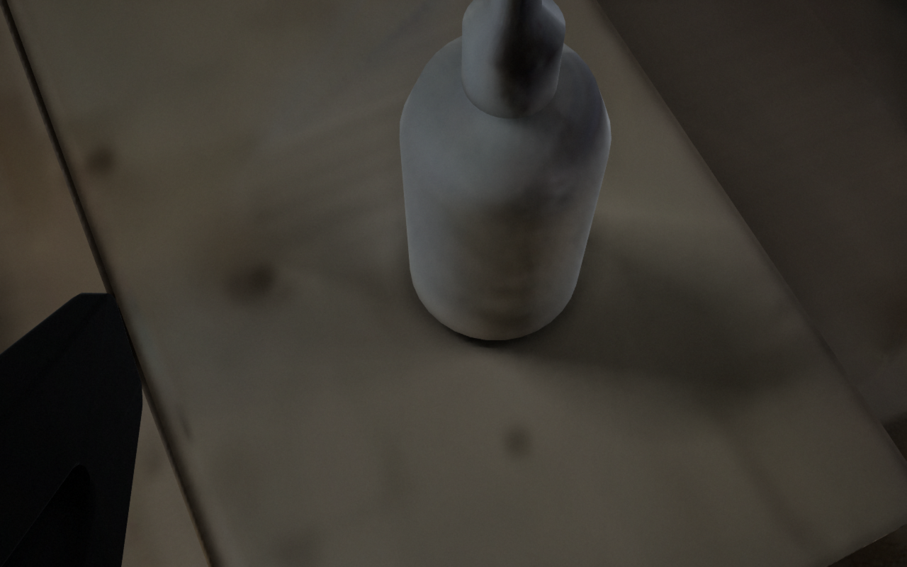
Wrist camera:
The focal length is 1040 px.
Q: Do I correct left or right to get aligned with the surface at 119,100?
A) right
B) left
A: B
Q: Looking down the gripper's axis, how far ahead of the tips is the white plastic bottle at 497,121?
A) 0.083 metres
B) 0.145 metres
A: A
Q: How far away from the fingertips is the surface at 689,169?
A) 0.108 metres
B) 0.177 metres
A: B
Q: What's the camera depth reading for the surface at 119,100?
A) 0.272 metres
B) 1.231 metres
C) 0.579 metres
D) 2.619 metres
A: A
